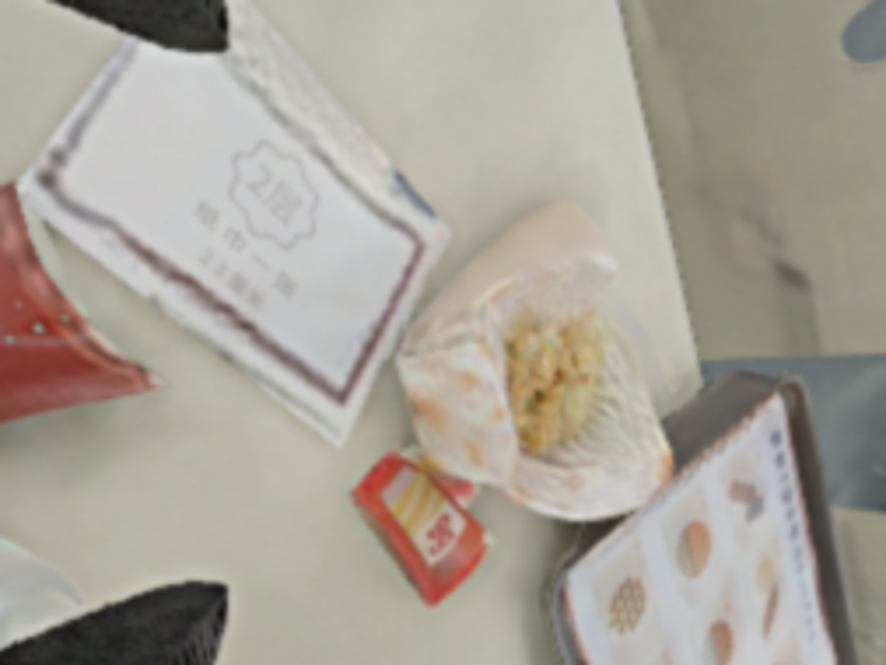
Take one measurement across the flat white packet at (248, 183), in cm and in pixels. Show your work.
Real size ≈ 17.1 cm
Endpoints: (101, 69), (411, 311)
Size in pixels = √((411 − 101)² + (311 − 69)²) = 393 px
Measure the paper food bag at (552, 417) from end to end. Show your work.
Real size ≈ 15.4 cm
Endpoints: (470, 263), (606, 517)
Size in pixels = √((606 − 470)² + (517 − 263)²) = 288 px
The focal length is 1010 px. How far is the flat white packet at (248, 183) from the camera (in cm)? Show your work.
Distance = focal length × real size ÷ size in pixels = 1010 × 17.1 ÷ 393 = 43.9 cm
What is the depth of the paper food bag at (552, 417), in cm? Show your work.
Distance = focal length × real size ÷ size in pixels = 1010 × 15.4 ÷ 288 = 54.0 cm
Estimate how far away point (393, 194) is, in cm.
48.7
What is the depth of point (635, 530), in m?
0.637
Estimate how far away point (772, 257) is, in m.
0.916
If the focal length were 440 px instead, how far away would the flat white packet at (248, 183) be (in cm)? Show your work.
Distance = focal length × real size ÷ size in pixels = 440 × 17.1 ÷ 393 = 19.1 cm
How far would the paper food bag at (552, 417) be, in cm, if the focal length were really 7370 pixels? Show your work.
Distance = focal length × real size ÷ size in pixels = 7370 × 15.4 ÷ 288 = 394.1 cm
